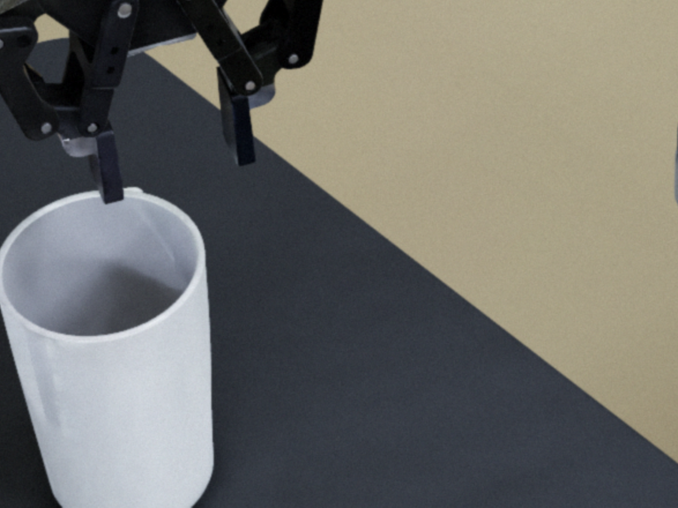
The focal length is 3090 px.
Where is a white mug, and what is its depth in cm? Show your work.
Pixel: (128, 269)
Edge pixels: (13, 357), (210, 344)
Span in pixels = √((210 - 13)² + (357 - 344)²) = 197 px
True span ≈ 7.9 cm
Distance from the camera = focal length · true span / span in pixels = 3090 · 7.9 / 197 = 123.9 cm
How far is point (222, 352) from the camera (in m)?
1.36
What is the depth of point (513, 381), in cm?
133.4
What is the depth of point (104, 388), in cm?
121.3
